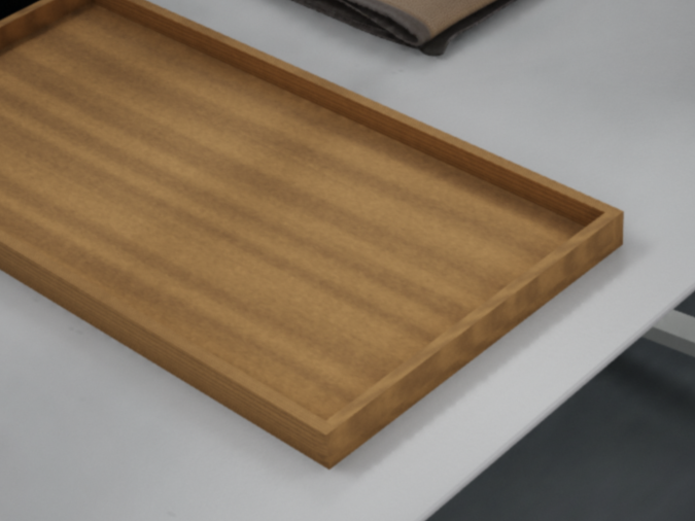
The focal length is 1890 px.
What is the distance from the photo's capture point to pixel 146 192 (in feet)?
4.014

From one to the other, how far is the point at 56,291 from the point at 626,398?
121.9cm

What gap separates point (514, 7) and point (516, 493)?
850 millimetres

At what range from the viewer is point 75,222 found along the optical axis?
1201 mm

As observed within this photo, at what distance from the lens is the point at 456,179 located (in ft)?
3.976

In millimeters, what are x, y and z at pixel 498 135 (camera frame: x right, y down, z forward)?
(101, -84, 1265)

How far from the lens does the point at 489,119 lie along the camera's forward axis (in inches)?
50.42

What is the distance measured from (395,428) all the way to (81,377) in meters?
0.189

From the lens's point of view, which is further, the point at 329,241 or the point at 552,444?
the point at 552,444

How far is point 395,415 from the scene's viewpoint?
104.2cm

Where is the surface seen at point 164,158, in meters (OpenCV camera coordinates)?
(-0.122, -0.068, 1.254)

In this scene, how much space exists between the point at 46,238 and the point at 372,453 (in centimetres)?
28.8

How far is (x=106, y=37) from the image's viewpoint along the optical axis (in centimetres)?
138.9

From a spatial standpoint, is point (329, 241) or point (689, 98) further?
point (689, 98)

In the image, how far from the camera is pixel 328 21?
4.603ft

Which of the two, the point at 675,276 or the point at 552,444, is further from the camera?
the point at 552,444

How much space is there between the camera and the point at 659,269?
1136 mm
